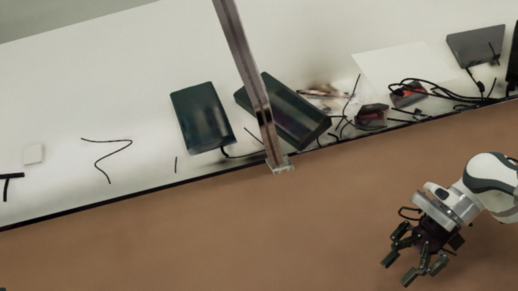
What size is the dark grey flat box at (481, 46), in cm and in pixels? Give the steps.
Physical size ≈ 14.9 cm
Edges: (452, 52), (503, 42)
Apparent size = √((503 − 452)² + (52 − 42)²) = 52 px
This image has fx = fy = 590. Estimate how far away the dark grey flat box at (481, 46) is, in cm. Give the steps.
Depth = focal length × physical size ÷ apparent size = 590 × 14.9 ÷ 52 = 169.1 cm
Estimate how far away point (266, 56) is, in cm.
193.6
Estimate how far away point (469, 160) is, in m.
1.260
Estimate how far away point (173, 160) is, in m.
1.809
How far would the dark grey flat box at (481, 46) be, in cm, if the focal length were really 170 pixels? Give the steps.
Depth = focal length × physical size ÷ apparent size = 170 × 14.9 ÷ 52 = 48.7 cm
